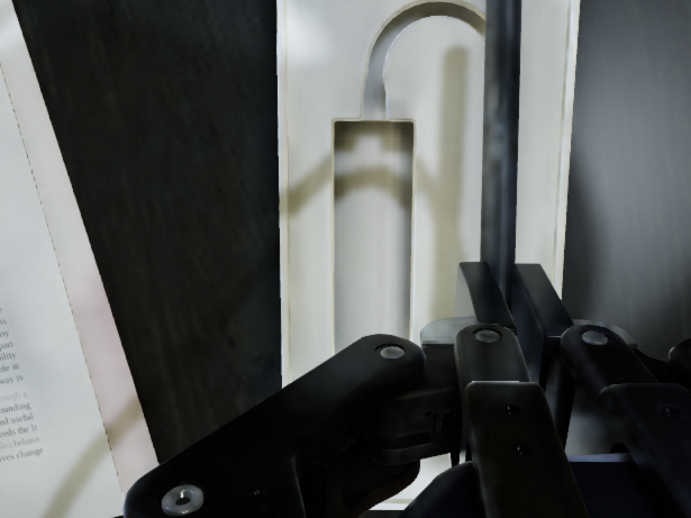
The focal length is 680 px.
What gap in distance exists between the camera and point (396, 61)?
21.4 centimetres

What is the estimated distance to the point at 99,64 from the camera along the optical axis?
9.16 inches

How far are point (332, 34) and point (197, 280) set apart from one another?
0.316 feet

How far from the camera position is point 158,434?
25.3cm

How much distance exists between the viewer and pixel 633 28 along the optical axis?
0.734 ft

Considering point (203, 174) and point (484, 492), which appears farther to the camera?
point (203, 174)

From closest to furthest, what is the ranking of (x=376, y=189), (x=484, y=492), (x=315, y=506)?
(x=484, y=492) → (x=315, y=506) → (x=376, y=189)

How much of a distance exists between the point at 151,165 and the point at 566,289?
0.499ft

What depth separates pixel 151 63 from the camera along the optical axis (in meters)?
0.232

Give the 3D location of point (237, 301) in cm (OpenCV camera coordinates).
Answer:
(-3.9, 1.5, 24.4)

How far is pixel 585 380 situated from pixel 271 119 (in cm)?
15.3

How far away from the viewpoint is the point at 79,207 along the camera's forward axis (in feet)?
0.789

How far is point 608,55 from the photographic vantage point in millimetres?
225

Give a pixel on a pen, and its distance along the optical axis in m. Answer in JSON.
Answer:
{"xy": [494, 238], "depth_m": 0.166}

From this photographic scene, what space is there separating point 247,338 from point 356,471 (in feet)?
0.416

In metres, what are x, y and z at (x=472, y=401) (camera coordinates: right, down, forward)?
(0.019, 0.021, 0.099)

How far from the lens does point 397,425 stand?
0.121 metres

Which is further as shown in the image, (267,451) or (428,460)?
(428,460)
